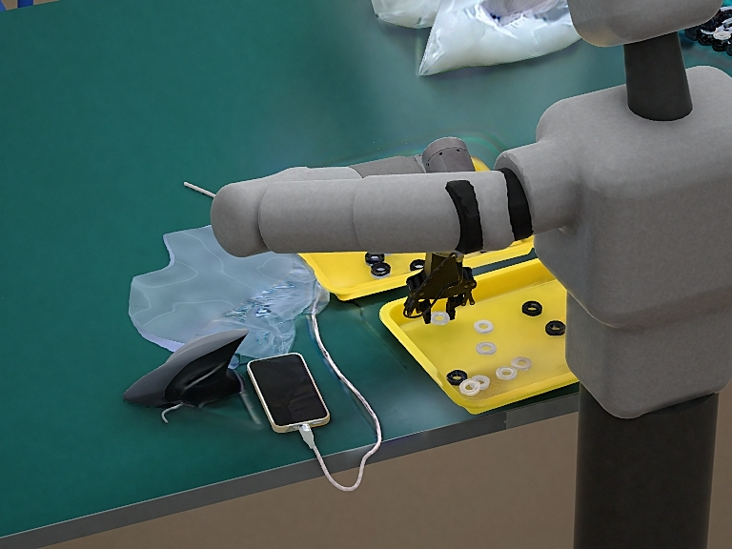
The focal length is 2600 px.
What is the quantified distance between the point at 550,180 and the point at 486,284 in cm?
63.1

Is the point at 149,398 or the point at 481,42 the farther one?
the point at 481,42

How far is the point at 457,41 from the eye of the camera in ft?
13.216

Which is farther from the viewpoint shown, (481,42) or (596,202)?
(481,42)

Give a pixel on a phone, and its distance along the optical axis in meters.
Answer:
(294, 406), 3.308 meters

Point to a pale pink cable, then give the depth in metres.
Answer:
(317, 453), 3.233 metres

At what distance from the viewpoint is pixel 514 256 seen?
141.77 inches

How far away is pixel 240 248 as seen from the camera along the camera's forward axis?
302.8cm

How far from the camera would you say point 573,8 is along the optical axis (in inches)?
114.51

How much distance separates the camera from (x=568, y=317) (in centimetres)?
310.9

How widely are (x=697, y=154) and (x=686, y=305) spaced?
0.197 m

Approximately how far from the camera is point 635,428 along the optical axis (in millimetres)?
3096

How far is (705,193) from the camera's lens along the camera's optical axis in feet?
9.510

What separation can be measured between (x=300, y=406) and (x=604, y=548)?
16.74 inches

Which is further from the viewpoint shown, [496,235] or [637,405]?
[637,405]

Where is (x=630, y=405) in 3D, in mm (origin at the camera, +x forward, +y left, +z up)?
(3063, -312, -154)

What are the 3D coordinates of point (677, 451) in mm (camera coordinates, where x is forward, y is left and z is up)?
(3117, -373, -212)

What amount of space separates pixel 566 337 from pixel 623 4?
0.486m

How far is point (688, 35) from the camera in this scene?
4.107 metres
